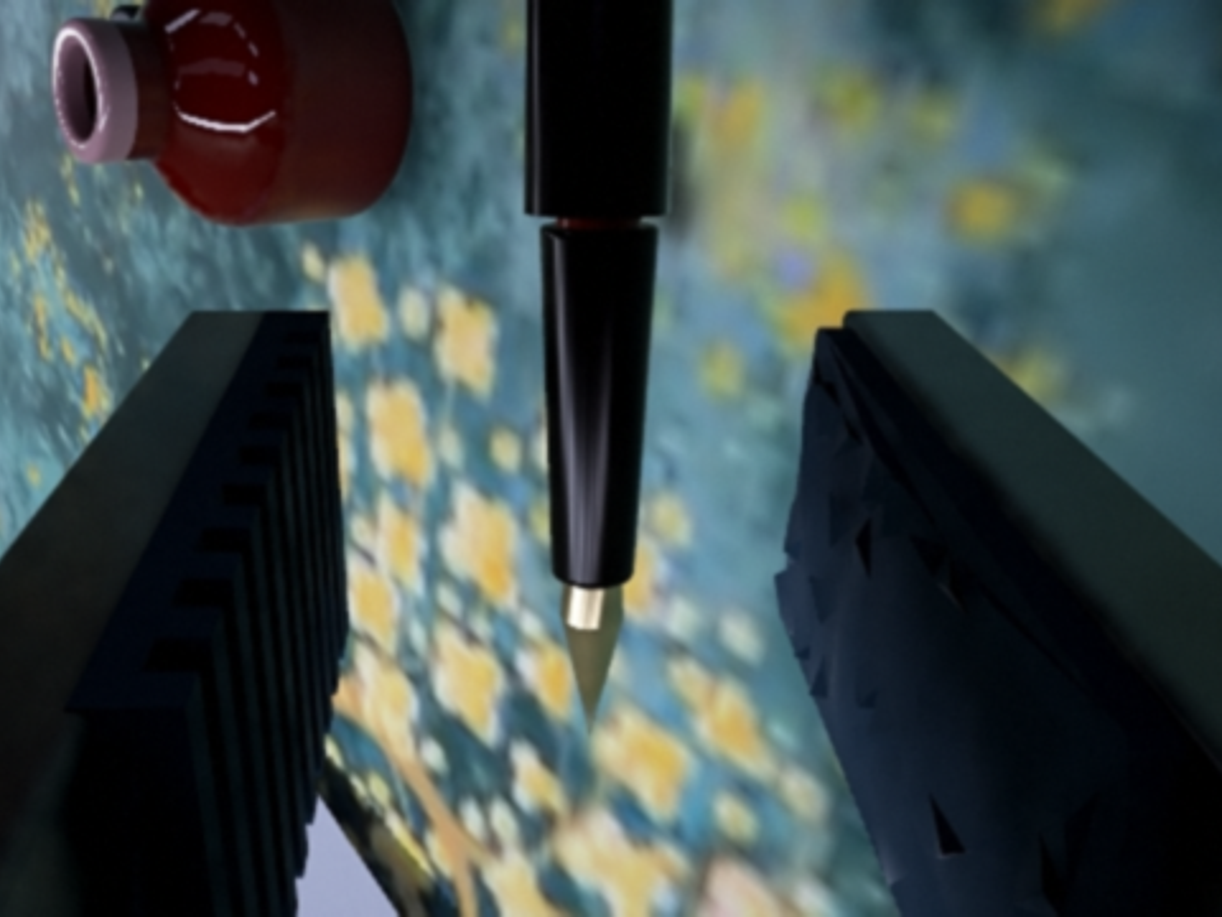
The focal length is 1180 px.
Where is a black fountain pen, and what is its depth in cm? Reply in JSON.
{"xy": [609, 375], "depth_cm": 9.3}
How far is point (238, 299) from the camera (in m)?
0.266
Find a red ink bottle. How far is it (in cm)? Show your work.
Pixel: (171, 98)
Edges: (56, 114), (412, 114)
Size in the image = 412 - 56 = 356 px
Actual size ≈ 5.7 cm
Depth = focal length · actual size / size in the image = 1180 · 5.7 / 356 = 18.9 cm
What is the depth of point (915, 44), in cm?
13.1
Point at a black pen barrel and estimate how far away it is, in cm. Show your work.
Pixel: (625, 110)
Edges: (525, 109), (672, 109)
Size in the image = 672 - 525 = 147 px
Actual size ≈ 1.1 cm
Depth = focal length · actual size / size in the image = 1180 · 1.1 / 147 = 8.8 cm
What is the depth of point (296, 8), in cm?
18.4
